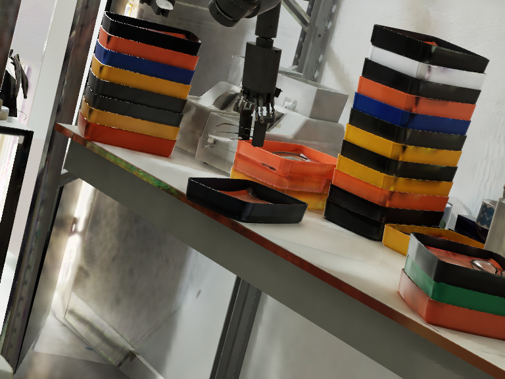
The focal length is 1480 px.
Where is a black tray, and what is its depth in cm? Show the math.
Pixel: (258, 212)
Opposite edges: (187, 181), (302, 220)
Apparent size = sqrt((302 - 187)^2 + (220 - 181)^2) = 121 px
Actual size: about 26.2 cm
Depth = focal length * actual size / apparent size = 1480 * 26.2 / 121 = 320.5 cm
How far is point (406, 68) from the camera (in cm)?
313.5
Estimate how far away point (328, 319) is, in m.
2.774
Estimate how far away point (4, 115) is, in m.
3.696
